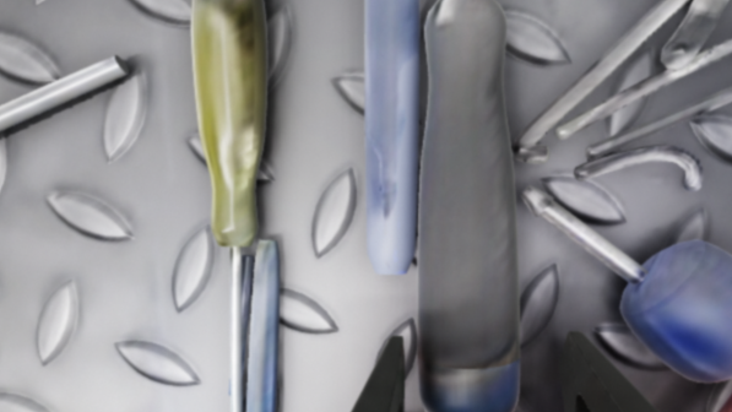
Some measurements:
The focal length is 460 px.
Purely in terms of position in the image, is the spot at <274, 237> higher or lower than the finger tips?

higher

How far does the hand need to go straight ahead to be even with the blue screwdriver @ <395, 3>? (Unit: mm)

58

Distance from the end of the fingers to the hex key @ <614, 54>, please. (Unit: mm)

89

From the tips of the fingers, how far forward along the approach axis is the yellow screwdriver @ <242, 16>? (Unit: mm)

54

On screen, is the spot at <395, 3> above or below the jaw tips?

above

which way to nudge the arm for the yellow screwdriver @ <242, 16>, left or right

left

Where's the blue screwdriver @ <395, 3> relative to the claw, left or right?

left

